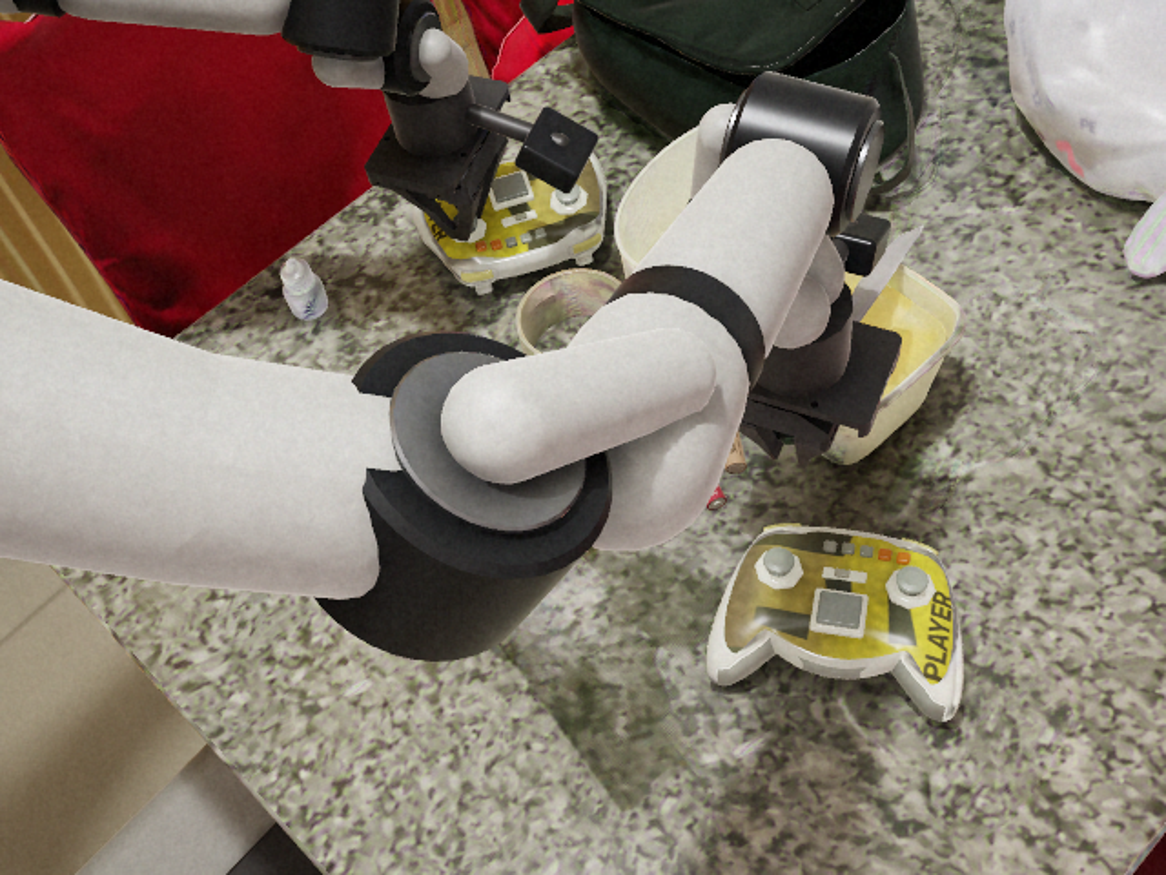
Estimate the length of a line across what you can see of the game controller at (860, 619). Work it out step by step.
True size ≈ 14.0 cm
Edge pixels: (723, 596), (961, 636)
Apparent size = √((961 - 723)² + (636 - 596)²) = 241 px
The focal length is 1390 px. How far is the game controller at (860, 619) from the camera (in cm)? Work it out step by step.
Distance from the camera = focal length · true size / apparent size = 1390 · 14.0 / 241 = 80.7 cm
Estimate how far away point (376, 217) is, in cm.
109.3
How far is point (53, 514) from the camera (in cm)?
36.2
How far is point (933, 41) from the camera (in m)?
1.131
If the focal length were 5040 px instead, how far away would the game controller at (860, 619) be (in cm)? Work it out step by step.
Distance from the camera = focal length · true size / apparent size = 5040 · 14.0 / 241 = 292.8 cm
